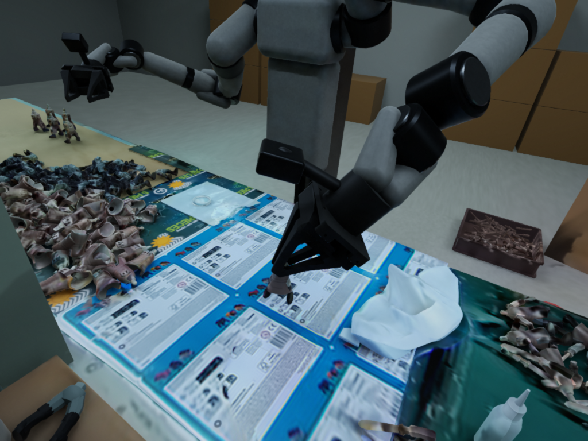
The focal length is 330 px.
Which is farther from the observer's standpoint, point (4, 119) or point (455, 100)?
point (4, 119)

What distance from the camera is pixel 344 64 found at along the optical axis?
874 mm

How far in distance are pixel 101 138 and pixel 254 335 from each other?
78.4 centimetres

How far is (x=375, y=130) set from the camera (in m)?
0.315

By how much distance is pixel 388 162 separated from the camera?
12.11 inches

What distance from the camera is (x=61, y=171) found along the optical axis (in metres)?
0.637

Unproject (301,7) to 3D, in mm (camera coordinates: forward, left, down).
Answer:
(680, -16, -437)

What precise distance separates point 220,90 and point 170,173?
16.95 inches

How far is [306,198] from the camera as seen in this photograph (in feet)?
1.174

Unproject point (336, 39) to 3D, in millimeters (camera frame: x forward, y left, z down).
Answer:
(689, -89, -378)

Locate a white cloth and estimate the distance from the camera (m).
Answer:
(408, 301), 0.420 m

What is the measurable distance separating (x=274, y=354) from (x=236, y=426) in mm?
81

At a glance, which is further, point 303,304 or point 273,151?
point 303,304

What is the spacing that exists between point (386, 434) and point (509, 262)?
1.768m

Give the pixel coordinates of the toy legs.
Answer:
(72, 397)

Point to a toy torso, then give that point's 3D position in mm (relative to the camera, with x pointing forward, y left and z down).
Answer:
(81, 282), at (427, 275, 80)

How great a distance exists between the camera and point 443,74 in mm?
304

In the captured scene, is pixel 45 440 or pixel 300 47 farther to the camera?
pixel 300 47

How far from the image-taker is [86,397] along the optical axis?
254 millimetres

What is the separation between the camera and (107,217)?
19.84 inches
